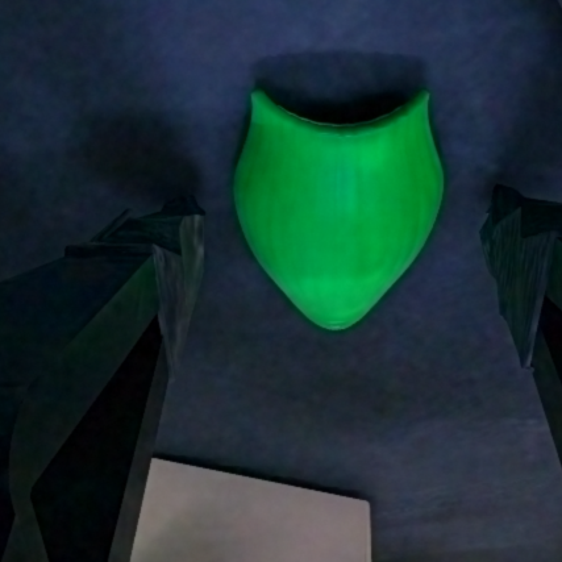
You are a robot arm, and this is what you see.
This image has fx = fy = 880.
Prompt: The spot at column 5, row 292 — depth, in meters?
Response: Approximately 0.104 meters.

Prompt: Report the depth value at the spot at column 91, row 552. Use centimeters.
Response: Approximately 10.8 centimeters.

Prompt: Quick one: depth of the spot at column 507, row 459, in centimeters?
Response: Approximately 22.9 centimeters.

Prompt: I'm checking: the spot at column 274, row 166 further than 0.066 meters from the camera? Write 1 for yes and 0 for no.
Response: 1

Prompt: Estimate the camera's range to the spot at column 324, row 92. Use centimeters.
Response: Approximately 13.1 centimeters.

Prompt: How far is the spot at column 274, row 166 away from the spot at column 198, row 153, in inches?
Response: Approximately 0.6 inches.

